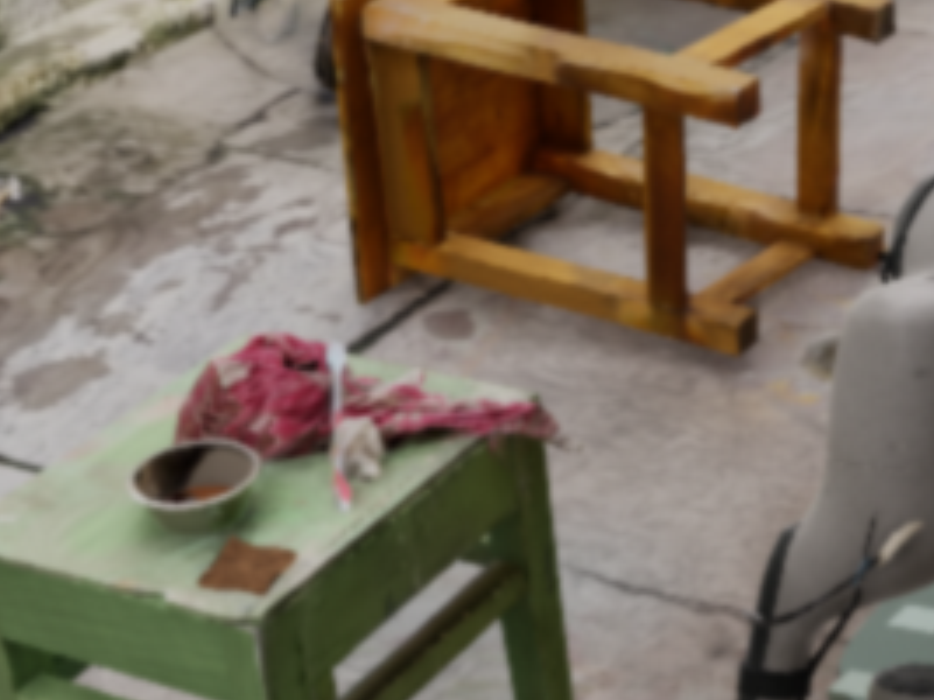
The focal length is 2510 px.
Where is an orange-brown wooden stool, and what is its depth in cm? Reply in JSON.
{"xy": [491, 110], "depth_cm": 342.7}
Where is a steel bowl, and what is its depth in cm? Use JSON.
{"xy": [197, 484], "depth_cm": 206.9}
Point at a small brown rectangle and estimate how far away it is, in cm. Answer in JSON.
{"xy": [260, 572], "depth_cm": 194.3}
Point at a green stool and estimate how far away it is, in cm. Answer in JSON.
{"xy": [43, 624], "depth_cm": 203.9}
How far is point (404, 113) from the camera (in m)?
3.21
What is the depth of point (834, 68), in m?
3.17
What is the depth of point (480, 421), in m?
2.10
